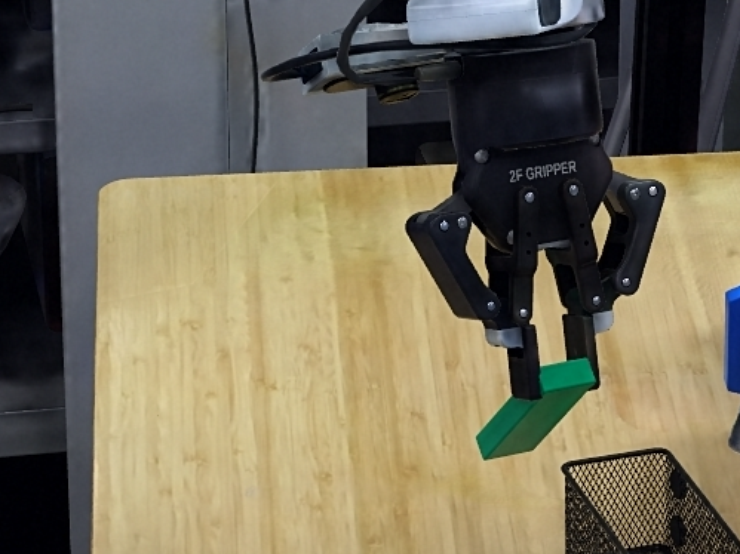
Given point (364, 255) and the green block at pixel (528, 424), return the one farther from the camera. point (364, 255)
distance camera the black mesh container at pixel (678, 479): 2.37 metres
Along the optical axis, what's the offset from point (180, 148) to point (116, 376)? -0.72 metres
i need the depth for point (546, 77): 2.22 metres
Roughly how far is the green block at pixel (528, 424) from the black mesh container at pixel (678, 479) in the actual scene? 0.11 metres
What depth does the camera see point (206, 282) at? 2.72 metres
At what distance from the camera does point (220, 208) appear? 2.81 metres
